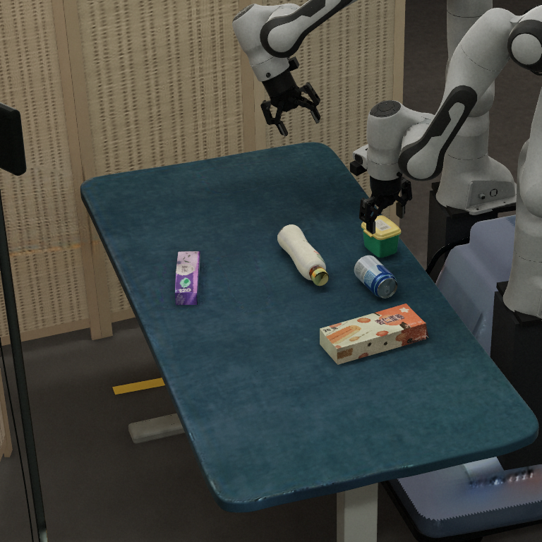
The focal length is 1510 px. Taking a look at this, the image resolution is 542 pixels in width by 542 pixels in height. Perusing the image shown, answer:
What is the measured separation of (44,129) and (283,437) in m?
1.55

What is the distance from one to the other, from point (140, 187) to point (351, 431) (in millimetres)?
1173

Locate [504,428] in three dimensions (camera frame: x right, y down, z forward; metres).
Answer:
(0.488, 0.327, 3.157)

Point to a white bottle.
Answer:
(296,238)

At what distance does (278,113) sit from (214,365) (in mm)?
778

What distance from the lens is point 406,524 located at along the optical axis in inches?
152.10

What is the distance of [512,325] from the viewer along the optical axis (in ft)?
11.49

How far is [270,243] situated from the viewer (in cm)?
379.4

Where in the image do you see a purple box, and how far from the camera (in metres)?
[185, 287], 3.567 metres

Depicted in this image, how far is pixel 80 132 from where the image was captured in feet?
14.32

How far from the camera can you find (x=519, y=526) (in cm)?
384.4

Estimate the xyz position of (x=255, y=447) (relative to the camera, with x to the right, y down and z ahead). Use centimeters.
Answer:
(-3.1, 36.3, 312.1)

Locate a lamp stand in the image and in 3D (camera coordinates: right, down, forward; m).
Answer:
(12, 299), at (-0.432, 0.048, 2.527)

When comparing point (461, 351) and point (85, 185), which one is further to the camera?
point (85, 185)

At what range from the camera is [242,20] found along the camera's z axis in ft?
12.18

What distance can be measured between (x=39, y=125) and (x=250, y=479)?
1.65 meters

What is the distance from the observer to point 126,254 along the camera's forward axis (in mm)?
3765

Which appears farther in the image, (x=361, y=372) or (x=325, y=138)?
(x=325, y=138)

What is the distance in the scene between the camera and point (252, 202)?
3968 millimetres

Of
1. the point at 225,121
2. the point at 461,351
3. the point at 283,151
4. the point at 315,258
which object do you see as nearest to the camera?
the point at 461,351
